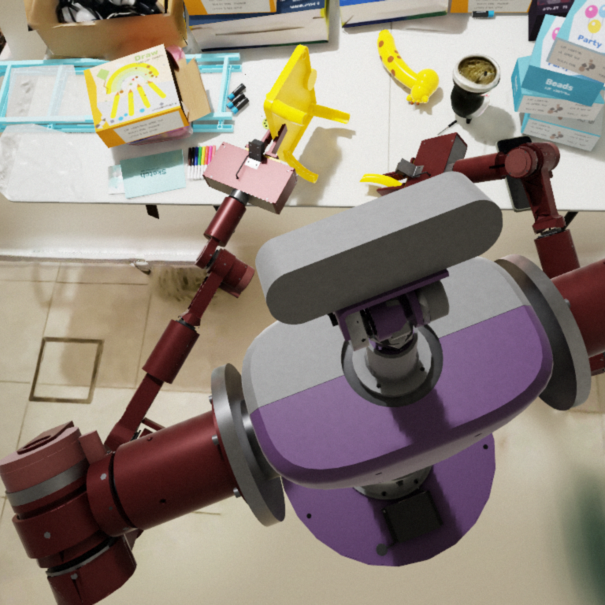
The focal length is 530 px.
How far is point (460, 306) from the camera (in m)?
0.493
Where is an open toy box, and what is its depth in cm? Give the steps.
Position in the image: (131, 110)
Edge pixels: (91, 109), (201, 77)
Apparent span = √((201 − 91)² + (109 − 77)²) = 115 px
Real span ≈ 25.0 cm
Distance = focal length × real span / apparent span = 530 × 25.0 / 115 = 115.2 cm
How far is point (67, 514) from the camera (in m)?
0.530
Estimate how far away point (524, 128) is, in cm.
113.4
